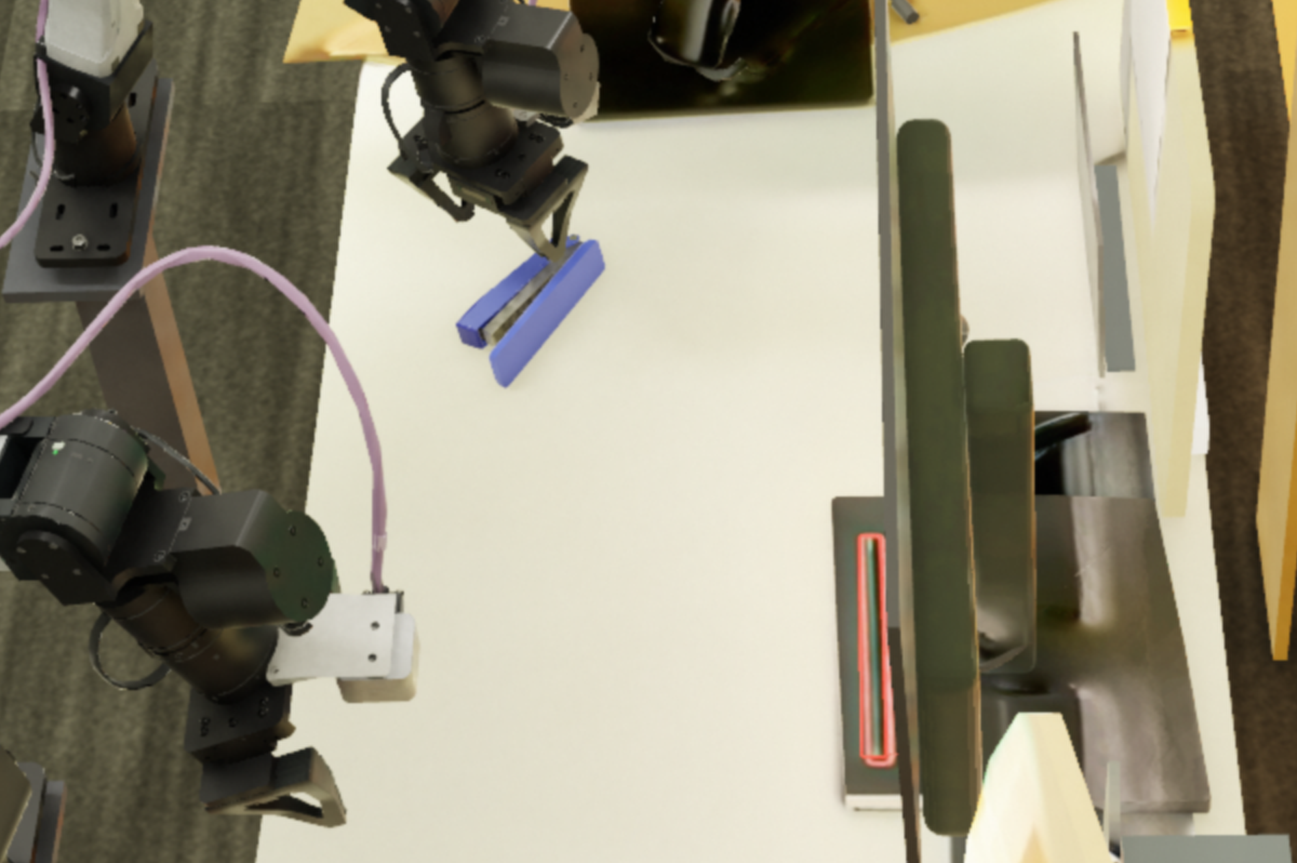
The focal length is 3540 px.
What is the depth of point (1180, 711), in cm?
224.5
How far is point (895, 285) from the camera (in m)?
2.12
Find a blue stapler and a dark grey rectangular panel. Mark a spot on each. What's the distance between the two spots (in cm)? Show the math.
Blue stapler: at (503, 317), depth ~ 252.7 cm
Dark grey rectangular panel: at (1117, 358), depth ~ 246.2 cm
Difference in the image plane ~ 42.7 cm
Depth difference = 252.7 - 246.2 = 6.5 cm
Straight-line distance = sqrt(difference in the image plane**2 + depth difference**2) = sqrt(42.7**2 + 6.5**2) = 43.2 cm
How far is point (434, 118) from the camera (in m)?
2.38
